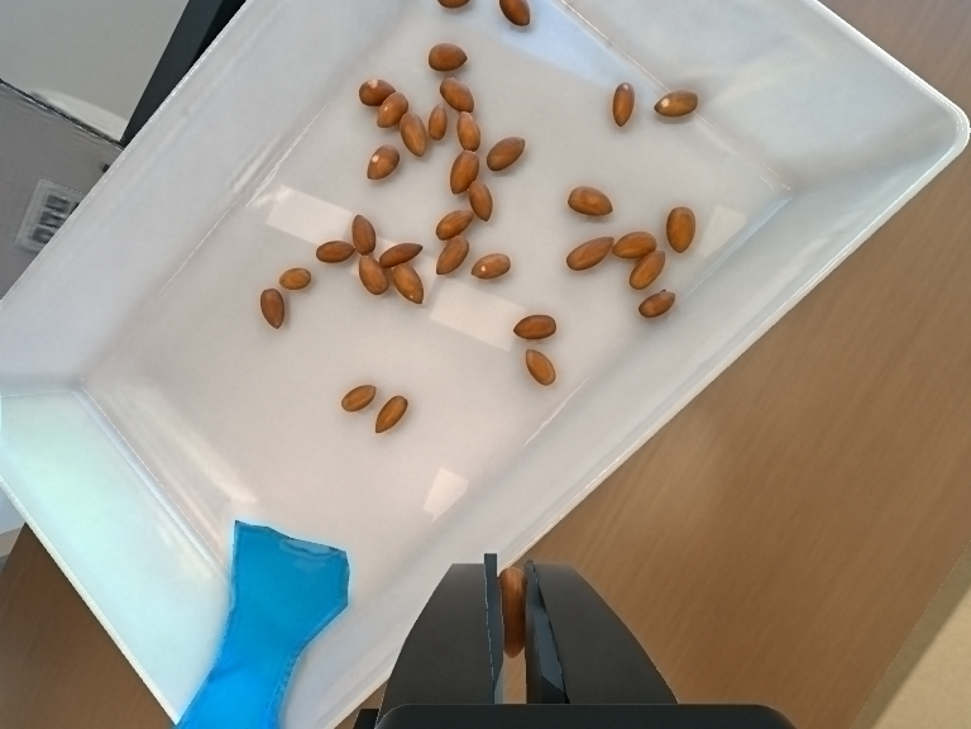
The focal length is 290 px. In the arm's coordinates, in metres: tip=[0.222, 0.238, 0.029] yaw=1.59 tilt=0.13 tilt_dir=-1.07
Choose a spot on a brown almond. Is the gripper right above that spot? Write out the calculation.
Brown almond: pixel (621, 109)
Going straight down, the gripper lands at: (513, 517)
Error right in the image ≈ 0.052 m
Error up in the image ≈ 0.184 m
Image right, in the arm's axes = (cos(yaw), sin(yaw)) = (cos(1.59), sin(1.59)) = (-0.019, 1.000)
Image up, in the arm's axes = (-sin(yaw), cos(yaw)) = (-1.000, -0.019)
Move = error right × image right + error up × image up = 0.052 × (-0.019, 1.000) + 0.184 × (-1.000, -0.019) = (-0.185, 0.049) m
Goal = tip + move = (0.222, 0.238) + (-0.185, 0.049) = (0.037, 0.287) m
Length of the move = √((-0.185)² + 0.049²) = 0.191 m
Lined up (within 0.02 m)? 0.191 ≥ 0.02, so no
